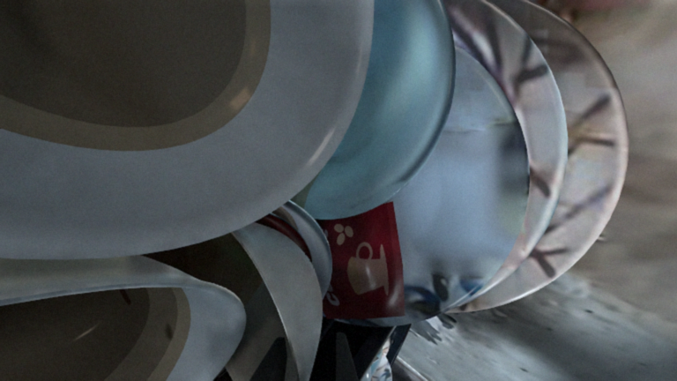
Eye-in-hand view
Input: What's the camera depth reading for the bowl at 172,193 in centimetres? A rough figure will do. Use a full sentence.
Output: The bowl at 172,193 sits 7 centimeters from the camera.
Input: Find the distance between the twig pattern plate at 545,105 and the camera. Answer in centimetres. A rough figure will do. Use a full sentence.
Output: The twig pattern plate at 545,105 is at a depth of 12 centimeters.
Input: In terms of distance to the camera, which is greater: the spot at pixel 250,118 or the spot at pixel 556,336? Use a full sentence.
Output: Comparing the spot at pixel 556,336 and the spot at pixel 250,118, the more distant object is the spot at pixel 556,336.
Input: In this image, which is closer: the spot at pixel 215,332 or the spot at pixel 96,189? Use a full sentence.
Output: Looking at the spot at pixel 215,332 and the spot at pixel 96,189, what sits nearer the lens is the spot at pixel 96,189.
